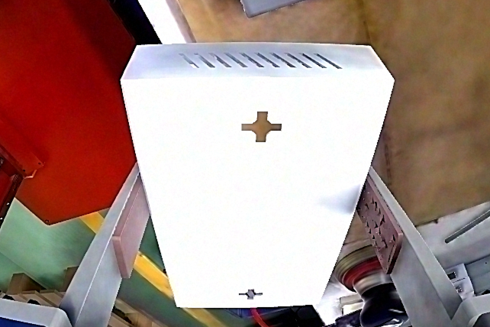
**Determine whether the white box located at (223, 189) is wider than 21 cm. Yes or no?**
No.

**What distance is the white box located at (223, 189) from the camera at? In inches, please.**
~5.9 in.

